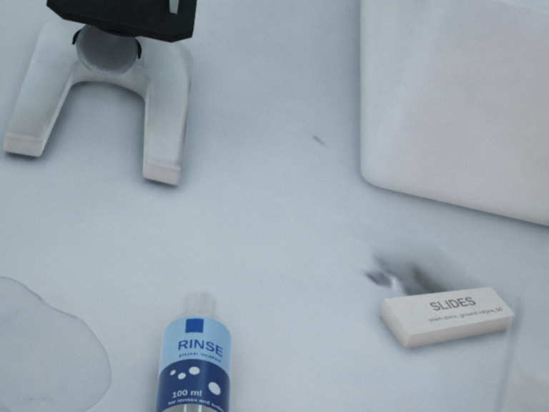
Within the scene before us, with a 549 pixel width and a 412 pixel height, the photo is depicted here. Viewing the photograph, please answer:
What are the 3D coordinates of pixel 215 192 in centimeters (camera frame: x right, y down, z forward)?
(-3.8, -0.9, 71.9)

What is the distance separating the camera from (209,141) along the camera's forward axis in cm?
76.1

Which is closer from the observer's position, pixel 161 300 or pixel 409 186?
pixel 161 300

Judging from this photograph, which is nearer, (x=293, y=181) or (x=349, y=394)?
(x=349, y=394)

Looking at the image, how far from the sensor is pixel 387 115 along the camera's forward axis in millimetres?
736

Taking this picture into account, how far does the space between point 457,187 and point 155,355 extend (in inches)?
10.48

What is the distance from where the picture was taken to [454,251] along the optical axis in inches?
28.77

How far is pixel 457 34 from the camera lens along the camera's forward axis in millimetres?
689

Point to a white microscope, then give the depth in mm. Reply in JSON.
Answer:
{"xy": [149, 41], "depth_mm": 797}

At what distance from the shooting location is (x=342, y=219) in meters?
0.729

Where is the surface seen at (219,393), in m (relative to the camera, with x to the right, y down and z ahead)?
(-0.027, 0.091, 0.542)

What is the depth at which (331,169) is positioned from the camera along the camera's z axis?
76.9 cm

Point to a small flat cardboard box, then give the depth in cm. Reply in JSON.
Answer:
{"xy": [465, 308], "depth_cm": 66.9}

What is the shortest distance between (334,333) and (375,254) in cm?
8.3

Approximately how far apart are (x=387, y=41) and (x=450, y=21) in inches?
4.08

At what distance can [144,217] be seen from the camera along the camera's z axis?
683 millimetres

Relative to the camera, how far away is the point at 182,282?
647 millimetres

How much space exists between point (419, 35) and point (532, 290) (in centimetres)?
18.0

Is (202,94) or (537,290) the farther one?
(202,94)
